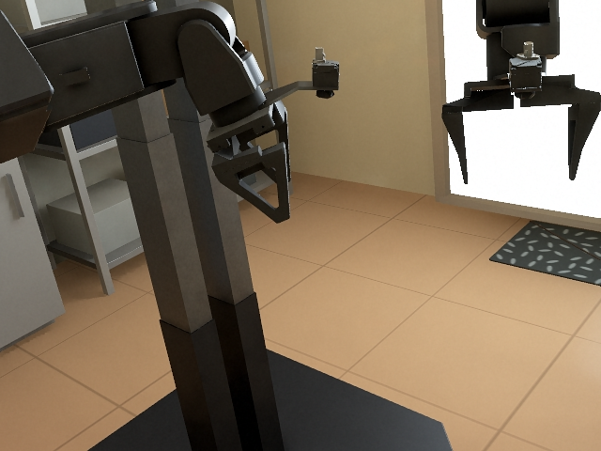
Roughly how far is the point at (138, 105) from the point at (255, 301) in the actual scene in centimeters? Just the number.

39.8

How far does the point at (255, 301) lie from the point of view of this shot in centimeters? Just the number.

115.6

What's the depth of the point at (0, 327) in this frame in centimeters? Just the number.

215.3

Where along the depth axis is the point at (42, 116), counting from the camera in centimeters? Just the number.

53.0

